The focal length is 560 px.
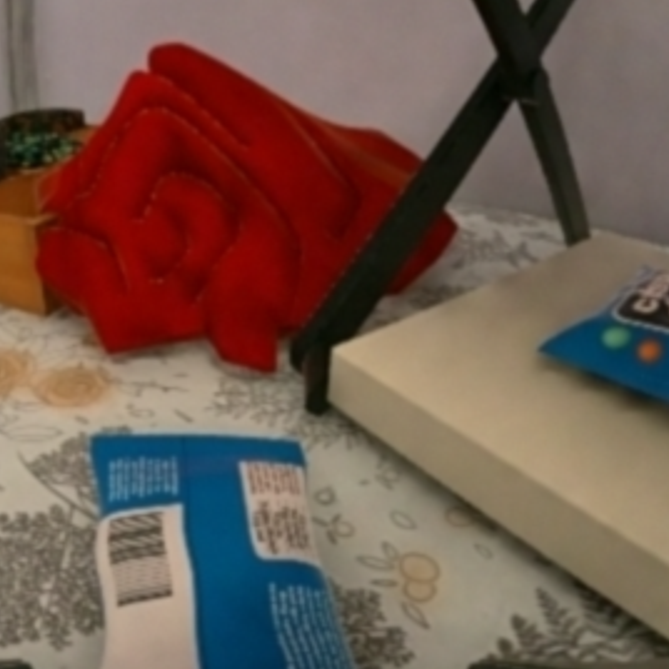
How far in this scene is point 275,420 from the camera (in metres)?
0.199

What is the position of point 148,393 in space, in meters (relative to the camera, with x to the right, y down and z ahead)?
(-0.070, 0.023, 0.204)

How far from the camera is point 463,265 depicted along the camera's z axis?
0.345m

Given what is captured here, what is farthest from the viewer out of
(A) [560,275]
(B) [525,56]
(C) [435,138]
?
(C) [435,138]

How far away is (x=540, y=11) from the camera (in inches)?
9.13

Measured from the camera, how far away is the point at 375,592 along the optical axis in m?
0.138

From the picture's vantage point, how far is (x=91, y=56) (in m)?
0.558

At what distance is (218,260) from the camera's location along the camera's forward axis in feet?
0.759

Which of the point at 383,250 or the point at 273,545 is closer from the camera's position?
the point at 273,545

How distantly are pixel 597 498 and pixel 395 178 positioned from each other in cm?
22.0

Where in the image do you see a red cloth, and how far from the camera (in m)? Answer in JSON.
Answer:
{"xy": [265, 193], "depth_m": 0.247}

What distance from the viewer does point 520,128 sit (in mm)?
454

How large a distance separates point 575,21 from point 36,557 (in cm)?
50.8

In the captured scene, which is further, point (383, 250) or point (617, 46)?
point (617, 46)

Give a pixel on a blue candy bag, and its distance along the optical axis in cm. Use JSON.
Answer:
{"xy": [200, 550], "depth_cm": 11.9}

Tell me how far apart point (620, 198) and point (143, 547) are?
0.478m

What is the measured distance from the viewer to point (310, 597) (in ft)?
0.375

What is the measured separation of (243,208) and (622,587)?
0.198m

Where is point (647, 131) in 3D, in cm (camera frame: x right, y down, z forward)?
(27.9, -16.6, 41.5)
